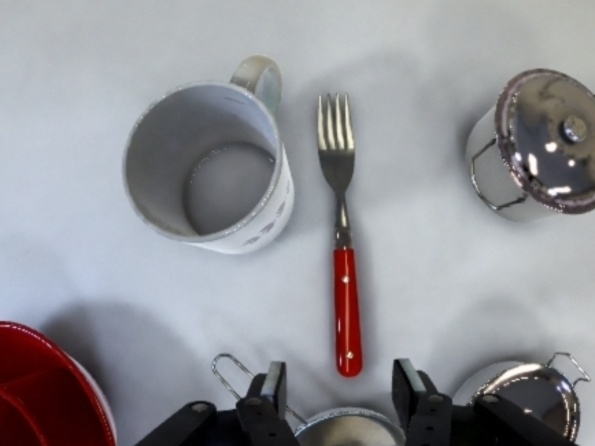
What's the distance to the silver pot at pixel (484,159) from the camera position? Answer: 9.5 in
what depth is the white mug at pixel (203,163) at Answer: 11.1 in
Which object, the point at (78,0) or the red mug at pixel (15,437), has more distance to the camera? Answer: The point at (78,0)
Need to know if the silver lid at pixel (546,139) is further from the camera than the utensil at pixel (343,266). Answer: No
